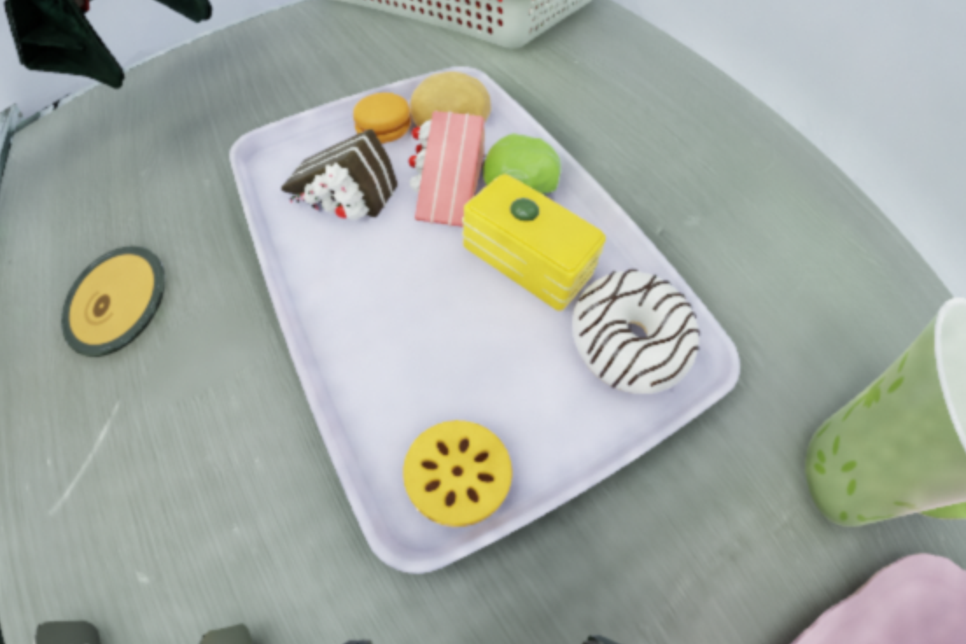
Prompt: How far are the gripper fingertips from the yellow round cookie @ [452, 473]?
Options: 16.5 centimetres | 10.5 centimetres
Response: 10.5 centimetres

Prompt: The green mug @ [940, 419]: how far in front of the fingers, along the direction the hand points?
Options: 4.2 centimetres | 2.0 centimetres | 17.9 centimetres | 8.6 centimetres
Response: 2.0 centimetres

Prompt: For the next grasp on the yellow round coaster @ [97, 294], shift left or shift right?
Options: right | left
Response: left

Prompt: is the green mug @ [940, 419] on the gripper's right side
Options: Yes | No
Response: Yes

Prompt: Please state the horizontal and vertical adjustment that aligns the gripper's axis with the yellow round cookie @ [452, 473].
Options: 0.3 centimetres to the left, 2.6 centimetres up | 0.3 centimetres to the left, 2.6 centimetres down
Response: 0.3 centimetres to the left, 2.6 centimetres down

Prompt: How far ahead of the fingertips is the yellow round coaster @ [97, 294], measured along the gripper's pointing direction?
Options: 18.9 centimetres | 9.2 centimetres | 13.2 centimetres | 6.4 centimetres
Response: 18.9 centimetres

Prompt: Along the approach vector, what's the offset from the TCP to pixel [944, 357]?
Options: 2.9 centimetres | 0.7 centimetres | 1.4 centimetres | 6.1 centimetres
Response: 6.1 centimetres

